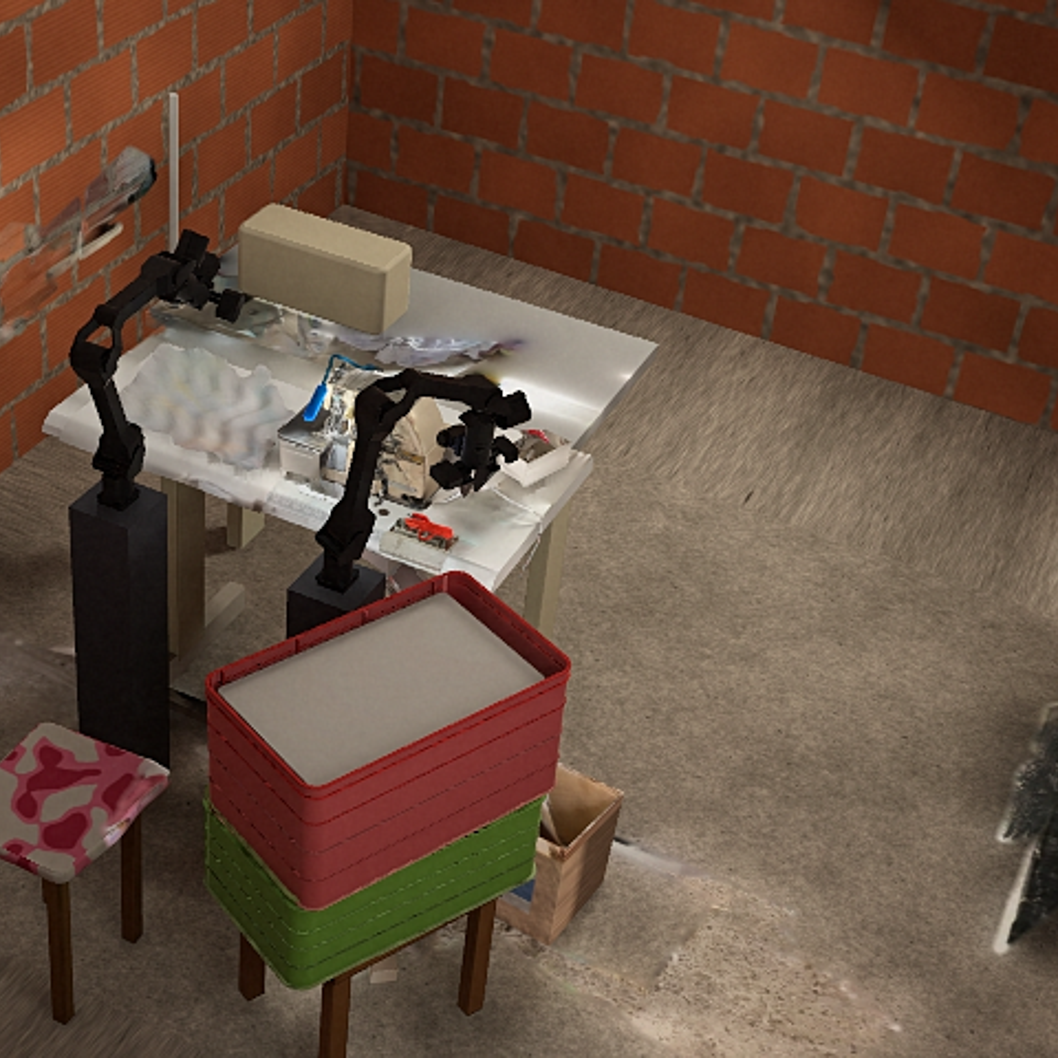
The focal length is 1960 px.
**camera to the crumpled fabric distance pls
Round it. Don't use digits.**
fourteen feet

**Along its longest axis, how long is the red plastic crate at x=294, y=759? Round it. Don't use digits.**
two feet

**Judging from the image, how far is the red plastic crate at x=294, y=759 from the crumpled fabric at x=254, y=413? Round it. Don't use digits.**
four feet

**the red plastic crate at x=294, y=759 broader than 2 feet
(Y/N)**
N

